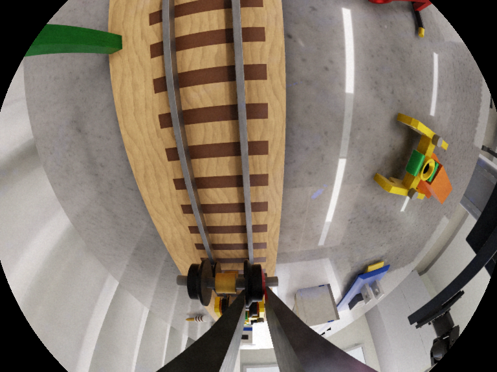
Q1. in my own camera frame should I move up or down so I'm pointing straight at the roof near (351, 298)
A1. down

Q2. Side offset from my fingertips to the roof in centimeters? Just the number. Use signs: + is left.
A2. -17.5

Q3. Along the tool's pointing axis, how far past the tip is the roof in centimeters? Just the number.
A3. 8.8

